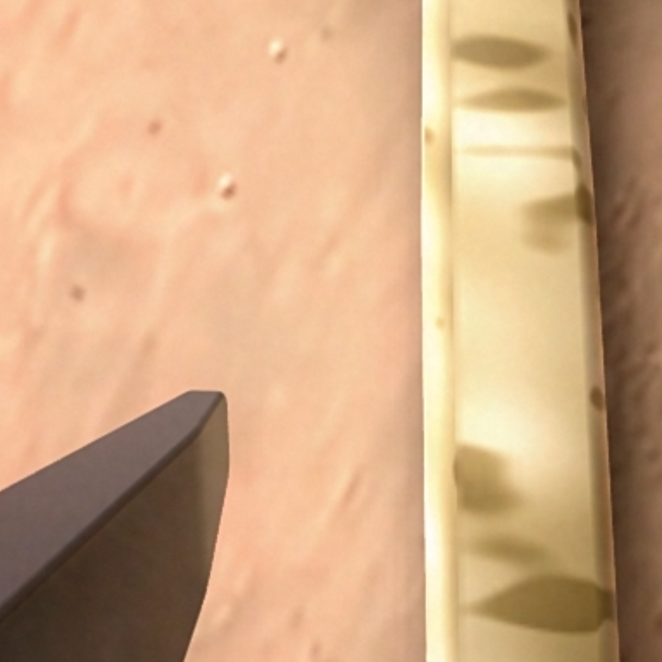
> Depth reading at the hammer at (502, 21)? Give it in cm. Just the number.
13.1
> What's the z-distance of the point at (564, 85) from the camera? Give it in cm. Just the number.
13.0
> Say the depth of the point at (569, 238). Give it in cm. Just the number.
12.8
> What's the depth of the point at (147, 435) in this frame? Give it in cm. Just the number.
9.4
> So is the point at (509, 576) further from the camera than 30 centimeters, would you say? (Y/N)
N
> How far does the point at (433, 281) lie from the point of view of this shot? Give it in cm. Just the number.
13.1
